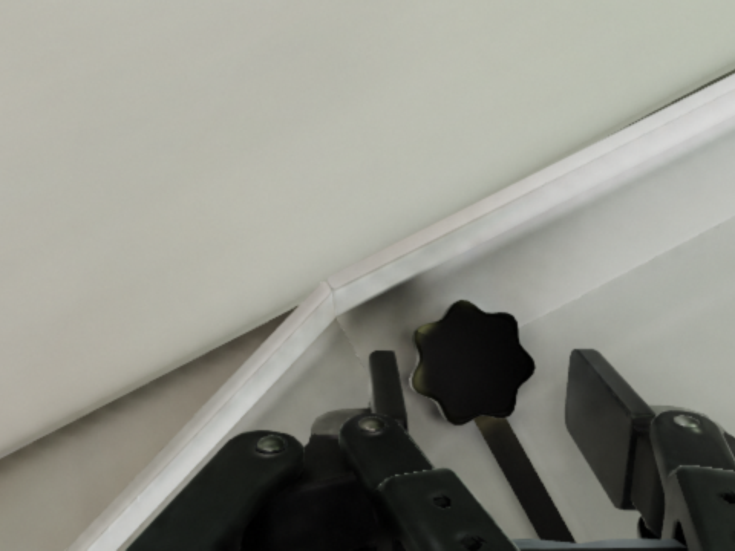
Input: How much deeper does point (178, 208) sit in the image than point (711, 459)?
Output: Point (178, 208) is farther from the camera than point (711, 459) by 6.6 cm.
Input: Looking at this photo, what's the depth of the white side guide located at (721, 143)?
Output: The white side guide located at (721, 143) is at a depth of 19.8 cm.
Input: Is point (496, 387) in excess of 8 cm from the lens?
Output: Yes.
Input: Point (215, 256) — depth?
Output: In camera coordinates, point (215, 256) has a depth of 17.3 cm.
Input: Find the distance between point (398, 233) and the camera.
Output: As far as I can tell, point (398, 233) is 17.6 cm from the camera.
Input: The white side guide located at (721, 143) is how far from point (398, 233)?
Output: The segment joining point (398, 233) and the white side guide located at (721, 143) has a length of 10.4 cm.
